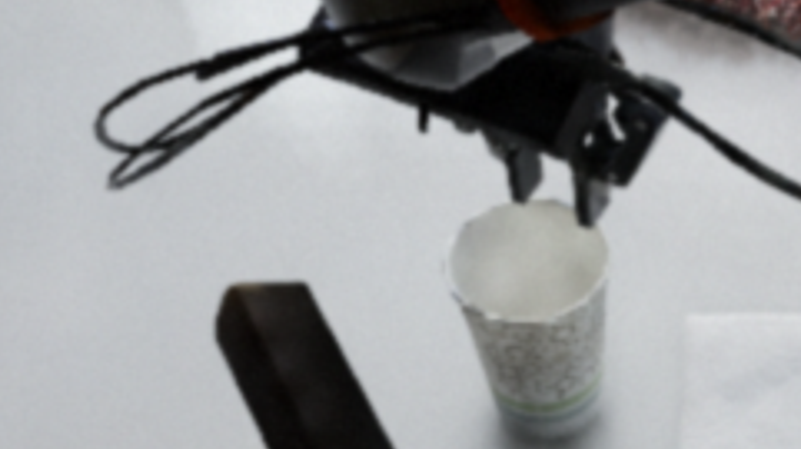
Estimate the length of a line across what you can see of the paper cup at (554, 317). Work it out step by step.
True size ~ 7.3 cm
Opposite edges: (465, 317), (604, 317)
Apparent size = 604 - 465 = 139 px
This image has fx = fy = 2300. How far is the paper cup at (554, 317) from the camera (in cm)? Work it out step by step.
Distance = focal length * true size / apparent size = 2300 * 7.3 / 139 = 120.8 cm
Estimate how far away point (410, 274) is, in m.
1.37
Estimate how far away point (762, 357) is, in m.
1.27
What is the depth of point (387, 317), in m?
1.35
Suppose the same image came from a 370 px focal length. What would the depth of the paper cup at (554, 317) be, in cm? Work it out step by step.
Distance = focal length * true size / apparent size = 370 * 7.3 / 139 = 19.4 cm
